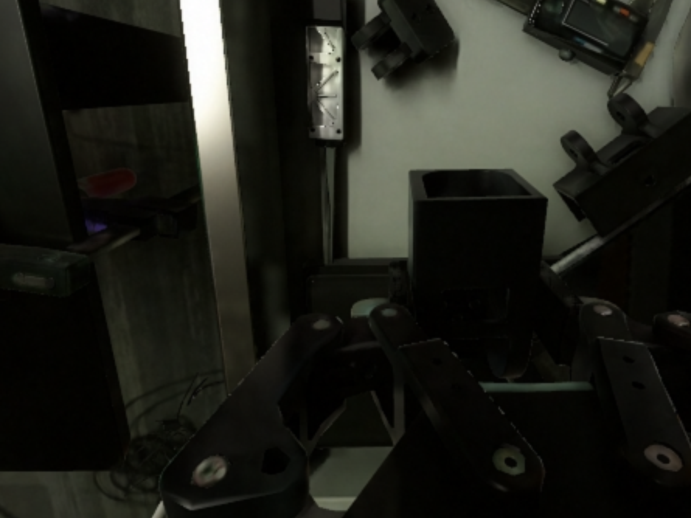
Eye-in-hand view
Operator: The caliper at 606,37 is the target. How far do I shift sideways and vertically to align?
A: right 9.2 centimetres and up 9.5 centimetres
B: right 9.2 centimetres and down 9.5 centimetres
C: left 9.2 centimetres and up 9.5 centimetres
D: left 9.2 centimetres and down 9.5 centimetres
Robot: A
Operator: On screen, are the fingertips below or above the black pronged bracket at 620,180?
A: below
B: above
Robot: A
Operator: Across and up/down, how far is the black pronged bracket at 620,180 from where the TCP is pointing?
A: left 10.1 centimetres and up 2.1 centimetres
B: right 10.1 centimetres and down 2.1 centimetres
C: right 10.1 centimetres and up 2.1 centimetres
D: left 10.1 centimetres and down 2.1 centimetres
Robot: C
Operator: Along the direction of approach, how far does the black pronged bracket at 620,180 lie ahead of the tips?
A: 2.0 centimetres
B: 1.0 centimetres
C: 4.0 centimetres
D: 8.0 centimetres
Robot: D
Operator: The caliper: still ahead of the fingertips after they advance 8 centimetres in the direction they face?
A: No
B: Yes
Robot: B
